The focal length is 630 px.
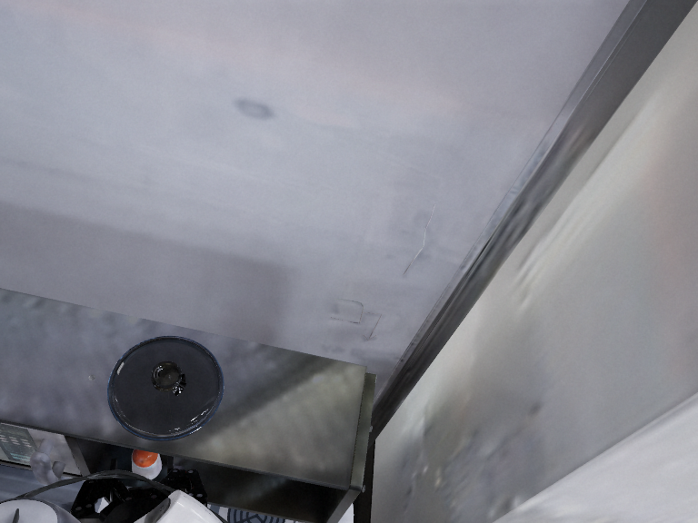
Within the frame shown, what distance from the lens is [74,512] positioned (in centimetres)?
65.9

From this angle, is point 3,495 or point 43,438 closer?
point 43,438

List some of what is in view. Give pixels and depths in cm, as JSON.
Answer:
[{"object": "glass pot lid", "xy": [187, 396], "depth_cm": 67.8}]

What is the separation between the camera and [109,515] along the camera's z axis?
64.4cm

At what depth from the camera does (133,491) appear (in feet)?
2.298

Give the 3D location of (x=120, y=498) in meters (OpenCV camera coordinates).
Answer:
(-0.246, 0.255, 0.680)

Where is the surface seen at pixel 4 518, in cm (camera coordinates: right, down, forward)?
(-25.3, 18.9, 46.4)

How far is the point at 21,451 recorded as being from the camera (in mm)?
730

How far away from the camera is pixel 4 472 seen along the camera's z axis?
0.949 m

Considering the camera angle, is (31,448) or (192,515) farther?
(31,448)

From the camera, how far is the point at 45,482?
2.311 ft

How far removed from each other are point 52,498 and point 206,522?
0.529 m

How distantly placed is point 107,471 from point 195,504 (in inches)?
4.28

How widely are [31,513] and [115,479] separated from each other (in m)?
0.250

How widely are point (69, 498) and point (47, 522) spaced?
0.578 metres

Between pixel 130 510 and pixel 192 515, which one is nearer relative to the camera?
pixel 192 515

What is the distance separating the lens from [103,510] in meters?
0.667

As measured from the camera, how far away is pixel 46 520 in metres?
0.471
